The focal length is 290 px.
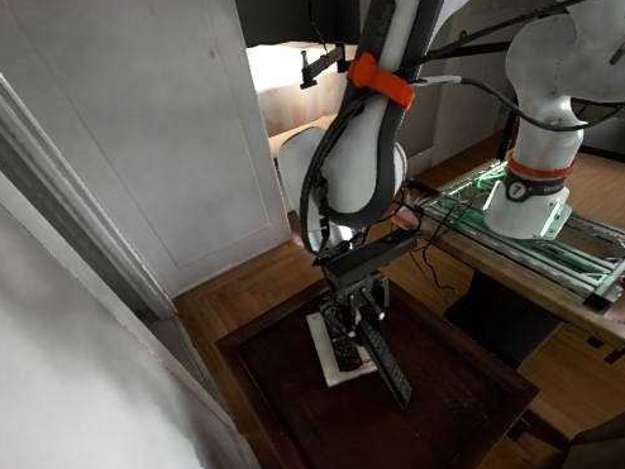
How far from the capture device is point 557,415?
0.902 metres

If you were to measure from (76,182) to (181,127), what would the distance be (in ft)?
1.550

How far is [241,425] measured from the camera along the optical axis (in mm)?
1095

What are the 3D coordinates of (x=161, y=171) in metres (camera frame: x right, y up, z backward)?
(-0.665, 0.245, -1.488)

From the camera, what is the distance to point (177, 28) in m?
1.339

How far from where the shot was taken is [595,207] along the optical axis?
2.528ft

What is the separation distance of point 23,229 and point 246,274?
142.1 centimetres

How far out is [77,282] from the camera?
520 mm

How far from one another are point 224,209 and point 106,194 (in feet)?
1.691

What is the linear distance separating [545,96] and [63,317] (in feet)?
2.725

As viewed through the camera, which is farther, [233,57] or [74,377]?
[233,57]

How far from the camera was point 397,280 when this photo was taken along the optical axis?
5.273ft

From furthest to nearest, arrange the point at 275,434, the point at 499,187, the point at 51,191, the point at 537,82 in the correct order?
the point at 51,191, the point at 499,187, the point at 537,82, the point at 275,434

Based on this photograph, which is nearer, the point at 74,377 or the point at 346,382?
the point at 74,377

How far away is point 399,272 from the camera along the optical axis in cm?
165.5

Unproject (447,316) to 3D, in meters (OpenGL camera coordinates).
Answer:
(0.609, -0.384, -1.168)

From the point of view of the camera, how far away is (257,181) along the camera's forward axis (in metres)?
1.767

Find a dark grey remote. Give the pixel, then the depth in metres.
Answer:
(371, 339), 0.477 metres
